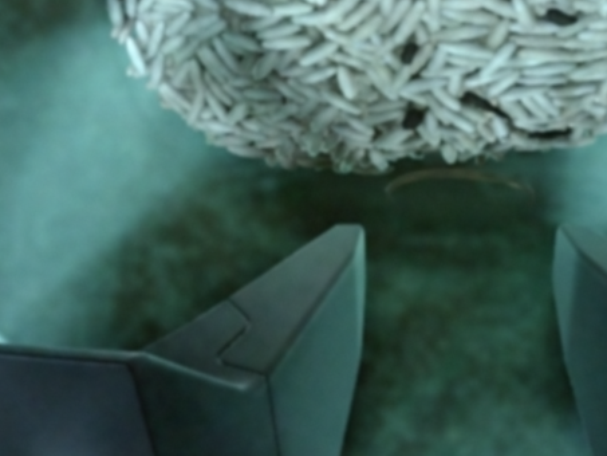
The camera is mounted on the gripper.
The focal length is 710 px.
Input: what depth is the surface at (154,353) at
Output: 6.6 cm
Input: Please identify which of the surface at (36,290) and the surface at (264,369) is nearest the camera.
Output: the surface at (264,369)
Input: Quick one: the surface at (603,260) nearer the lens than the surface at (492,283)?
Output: yes
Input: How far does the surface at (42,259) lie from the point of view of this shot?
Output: 8.6 cm
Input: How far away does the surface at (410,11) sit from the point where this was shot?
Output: 8.2 cm
